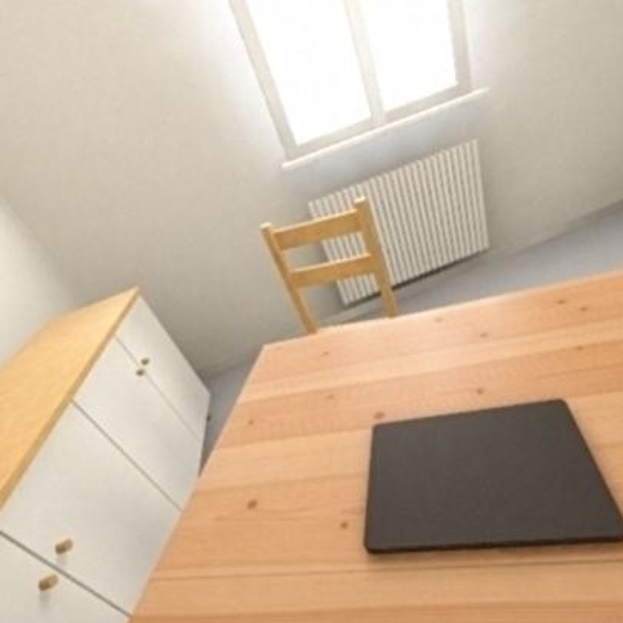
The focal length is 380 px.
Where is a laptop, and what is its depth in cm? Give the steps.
Location: (511, 499)
Edge pixels: (367, 481), (599, 470)
Span in pixels = √((599 − 367)² + (481 − 470)²) = 232 px
True span ≈ 30.4 cm
Depth = focal length × true span ÷ span in pixels = 380 × 30.4 ÷ 232 = 49.8 cm
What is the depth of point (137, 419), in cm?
134.0
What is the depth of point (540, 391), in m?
0.617
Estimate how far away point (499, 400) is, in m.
0.627
